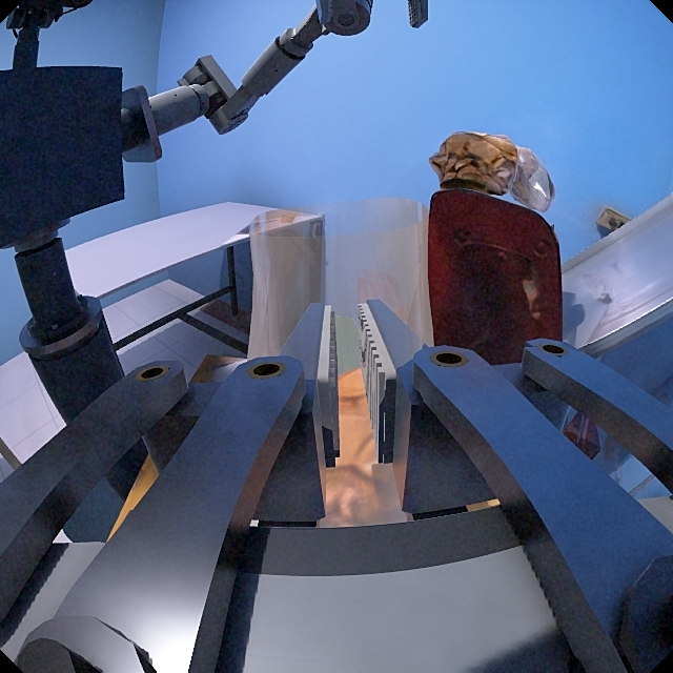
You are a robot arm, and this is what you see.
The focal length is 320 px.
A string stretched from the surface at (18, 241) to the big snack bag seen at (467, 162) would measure 61.8 centimeters.
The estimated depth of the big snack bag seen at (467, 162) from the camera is 36.8 centimeters.
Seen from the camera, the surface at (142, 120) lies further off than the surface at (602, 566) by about 34.4 centimeters.
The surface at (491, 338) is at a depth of 45.0 centimeters.
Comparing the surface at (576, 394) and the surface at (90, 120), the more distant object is the surface at (90, 120).
